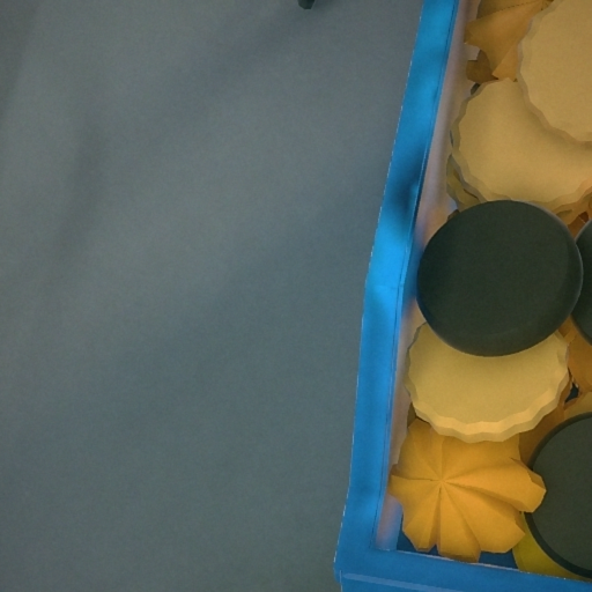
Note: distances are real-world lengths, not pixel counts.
Q: distance between the spot at (110, 494) and the spot at (116, 95)? Roughly is fine. Answer in a sentence.
The segment joining the spot at (110, 494) and the spot at (116, 95) has a length of 15 cm.
Is the spot at (163, 185) further back in the scene than the swirl toy cookie at pixel (442, 478)? (yes/no)
Yes.
Which sits in front relative to the camera, the spot at (375, 123) or the spot at (401, 355)? Answer in a sentence.
In the depth comparison of the spot at (375, 123) and the spot at (401, 355), the closer one is the spot at (401, 355).
So how far away from us is the dark toy cookie at pixel (498, 296) in this picture? Roughly is fine. Answer in a sentence.
Seen from the camera, the dark toy cookie at pixel (498, 296) lies at a depth of 55 cm.
The spot at (500, 475) or the spot at (116, 95): which one is farther away from the camera? Answer in a sentence.
For the spot at (500, 475) versus the spot at (116, 95), the deeper object is the spot at (116, 95).
How far is the swirl toy cookie at pixel (442, 478) to the dark toy cookie at pixel (498, 296)? Roughly is fine. Answer in a sentence.
The distance from the swirl toy cookie at pixel (442, 478) to the dark toy cookie at pixel (498, 296) is 5 cm.
What's the depth to the spot at (126, 571)? Roughly is fine. Answer in a sentence.
The z-distance from the camera to the spot at (126, 571) is 63 cm.
